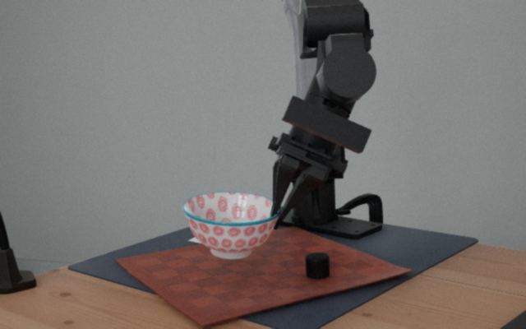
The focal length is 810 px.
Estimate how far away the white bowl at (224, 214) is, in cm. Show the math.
True size ~ 10.0 cm
Edge pixels: (189, 225), (274, 225)
Apparent size = 274 - 189 = 85 px
Distance from the camera = focal length * true size / apparent size = 810 * 10.0 / 85 = 95.3 cm
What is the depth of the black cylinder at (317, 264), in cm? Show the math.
True size ~ 3.3 cm
Edge pixels: (317, 252), (317, 278)
Apparent size = 278 - 252 = 26 px
Distance from the camera = focal length * true size / apparent size = 810 * 3.3 / 26 = 102.8 cm
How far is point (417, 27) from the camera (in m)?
2.633
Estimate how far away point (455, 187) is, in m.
2.687
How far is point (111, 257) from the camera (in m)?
1.096
